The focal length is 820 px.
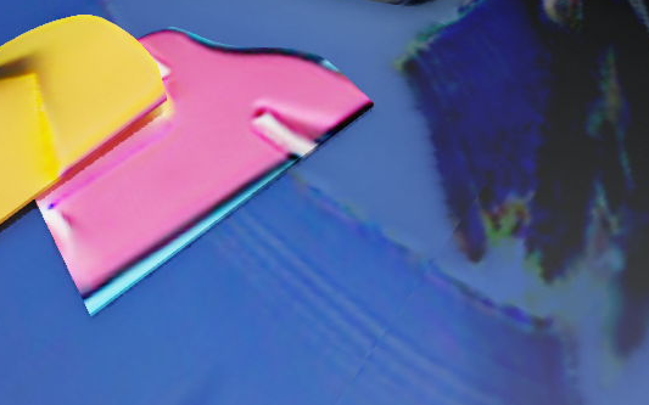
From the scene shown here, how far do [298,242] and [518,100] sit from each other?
0.059 metres

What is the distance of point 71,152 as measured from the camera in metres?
0.150

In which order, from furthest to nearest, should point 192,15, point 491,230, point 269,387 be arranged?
point 192,15
point 491,230
point 269,387

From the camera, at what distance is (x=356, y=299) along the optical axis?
5.24 inches

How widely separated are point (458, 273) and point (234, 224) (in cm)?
4.0

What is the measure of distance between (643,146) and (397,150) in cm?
4.8

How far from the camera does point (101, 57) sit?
0.168m

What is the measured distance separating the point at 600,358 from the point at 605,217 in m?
0.030

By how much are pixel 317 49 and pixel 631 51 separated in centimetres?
6.9

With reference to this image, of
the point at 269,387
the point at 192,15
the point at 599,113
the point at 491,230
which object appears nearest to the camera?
the point at 269,387

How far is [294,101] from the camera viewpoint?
165 mm

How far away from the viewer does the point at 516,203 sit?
0.148 m

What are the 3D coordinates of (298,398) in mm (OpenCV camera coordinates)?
(-4, 29, 121)

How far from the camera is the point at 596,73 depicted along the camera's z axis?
0.174 meters

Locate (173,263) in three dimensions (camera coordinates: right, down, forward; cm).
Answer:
(-2.5, 1.0, 13.8)

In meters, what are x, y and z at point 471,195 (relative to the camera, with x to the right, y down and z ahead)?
(0.027, -0.001, 0.149)

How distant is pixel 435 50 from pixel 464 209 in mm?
47

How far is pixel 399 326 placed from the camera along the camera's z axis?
0.426 ft

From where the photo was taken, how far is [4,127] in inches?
6.14

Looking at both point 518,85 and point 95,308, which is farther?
point 518,85

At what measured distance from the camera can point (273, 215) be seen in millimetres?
146

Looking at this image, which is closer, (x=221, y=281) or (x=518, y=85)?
(x=221, y=281)

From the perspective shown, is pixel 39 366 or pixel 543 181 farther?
pixel 543 181
